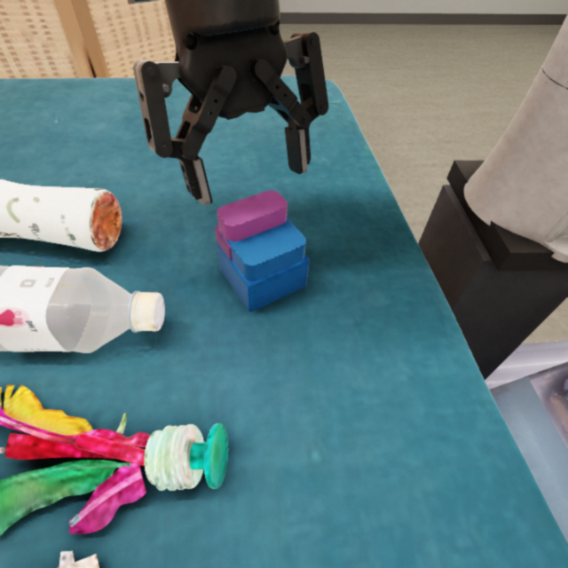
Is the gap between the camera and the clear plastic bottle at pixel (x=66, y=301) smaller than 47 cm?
yes
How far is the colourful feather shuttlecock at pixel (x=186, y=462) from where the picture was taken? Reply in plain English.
The colourful feather shuttlecock at pixel (x=186, y=462) sits about 24.2 cm away.
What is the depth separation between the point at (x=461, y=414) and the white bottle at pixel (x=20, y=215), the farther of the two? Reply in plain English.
Just about 6.1 cm.
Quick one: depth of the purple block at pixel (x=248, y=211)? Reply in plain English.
I'd estimate 32.8 cm.
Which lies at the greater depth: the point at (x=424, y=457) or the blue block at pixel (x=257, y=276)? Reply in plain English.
The more distant is the blue block at pixel (x=257, y=276).
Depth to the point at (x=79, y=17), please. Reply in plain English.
Depth: 76.4 cm.
